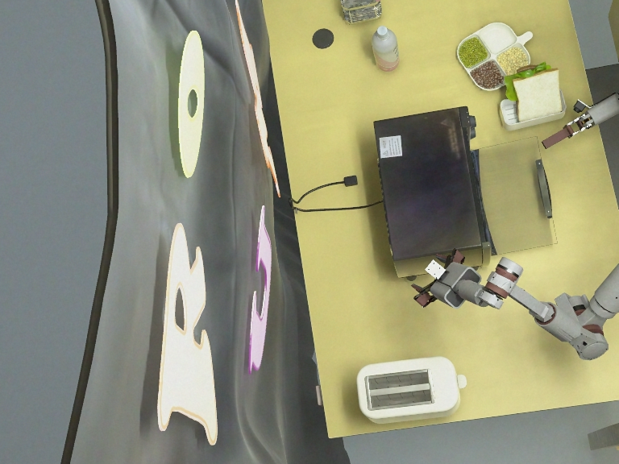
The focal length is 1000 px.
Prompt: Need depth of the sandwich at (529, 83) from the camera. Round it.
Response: approx. 2.5 m

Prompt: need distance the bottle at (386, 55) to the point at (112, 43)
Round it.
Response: approx. 1.4 m

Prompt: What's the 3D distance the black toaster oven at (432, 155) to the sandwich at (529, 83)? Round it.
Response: approx. 0.3 m

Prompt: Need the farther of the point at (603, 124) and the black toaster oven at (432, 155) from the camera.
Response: the point at (603, 124)

